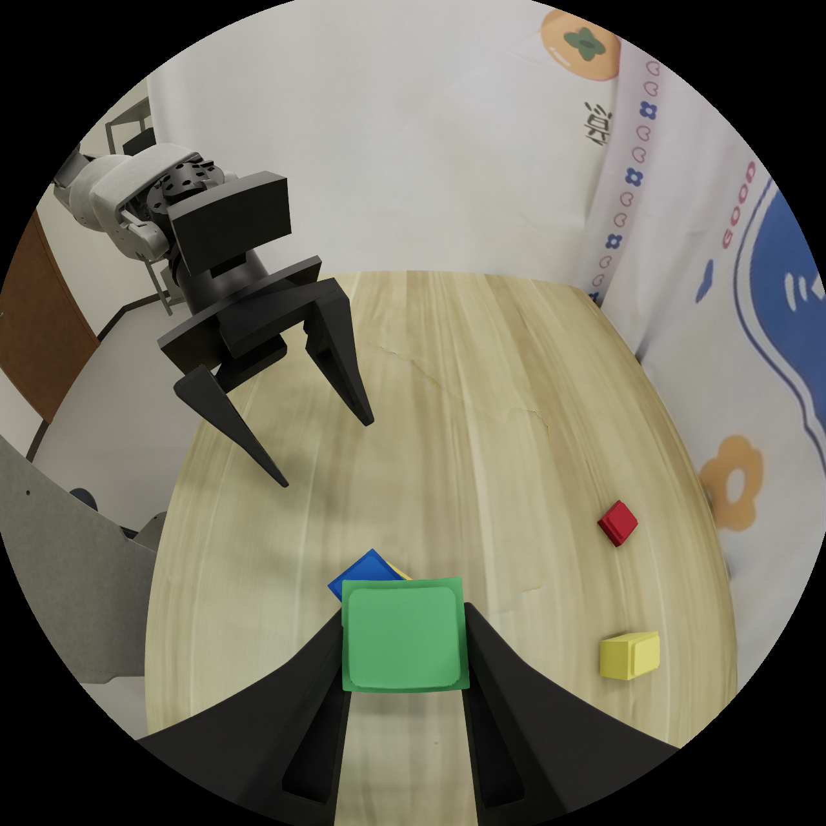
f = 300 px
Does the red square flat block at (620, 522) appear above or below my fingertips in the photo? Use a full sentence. The red square flat block at (620, 522) appears above the fingertips in the photo.
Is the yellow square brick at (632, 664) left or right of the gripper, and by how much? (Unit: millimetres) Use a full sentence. The left/right displacement of the yellow square brick at (632, 664) relative to the tool tip is 154 millimetres right.
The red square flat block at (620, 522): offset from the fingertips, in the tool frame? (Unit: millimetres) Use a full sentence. In the end effector's own frame, reaching the red square flat block at (620, 522) takes a move of 185 millimetres right, 59 millimetres down and 120 millimetres forward.
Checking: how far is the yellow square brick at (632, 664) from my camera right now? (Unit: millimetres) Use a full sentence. Relative to the camera, the yellow square brick at (632, 664) sits at a depth of 110 millimetres.
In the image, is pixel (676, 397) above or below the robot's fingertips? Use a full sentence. Pixel (676, 397) appears above the robot's fingertips in the image.
